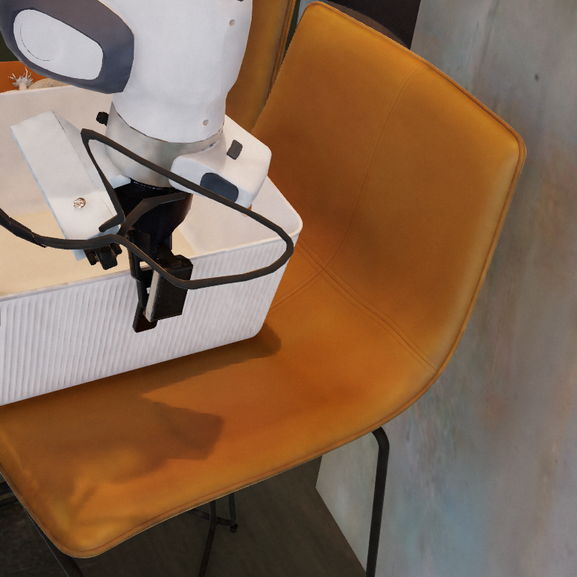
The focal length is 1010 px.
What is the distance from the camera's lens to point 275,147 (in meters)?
1.213

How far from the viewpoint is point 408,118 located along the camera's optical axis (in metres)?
1.053

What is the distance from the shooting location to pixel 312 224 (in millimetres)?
1193

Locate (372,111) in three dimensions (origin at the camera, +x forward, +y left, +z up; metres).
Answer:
(1.090, -0.090, 0.190)

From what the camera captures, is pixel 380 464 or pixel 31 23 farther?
pixel 380 464

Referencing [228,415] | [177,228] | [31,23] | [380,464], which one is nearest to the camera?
[31,23]

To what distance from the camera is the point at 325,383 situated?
3.442 ft

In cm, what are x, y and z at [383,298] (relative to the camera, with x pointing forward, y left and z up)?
(110.3, -10.3, -1.1)

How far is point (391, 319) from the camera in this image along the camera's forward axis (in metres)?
1.081

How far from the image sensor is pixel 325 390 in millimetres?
1040

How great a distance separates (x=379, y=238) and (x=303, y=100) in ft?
0.621

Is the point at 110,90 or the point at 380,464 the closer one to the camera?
the point at 110,90

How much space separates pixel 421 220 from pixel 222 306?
0.224 metres

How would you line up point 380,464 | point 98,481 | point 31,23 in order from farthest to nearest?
point 380,464, point 98,481, point 31,23

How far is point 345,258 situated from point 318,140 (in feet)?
0.455

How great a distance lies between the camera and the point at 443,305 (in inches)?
40.41

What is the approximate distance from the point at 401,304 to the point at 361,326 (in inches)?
2.14

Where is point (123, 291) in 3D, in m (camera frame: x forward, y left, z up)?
(0.925, 0.151, -0.002)

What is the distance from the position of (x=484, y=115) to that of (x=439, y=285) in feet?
0.576

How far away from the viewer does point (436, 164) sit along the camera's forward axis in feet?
3.358

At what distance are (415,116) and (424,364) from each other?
25.5 centimetres

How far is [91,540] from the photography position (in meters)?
0.832

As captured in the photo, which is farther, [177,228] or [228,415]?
[177,228]
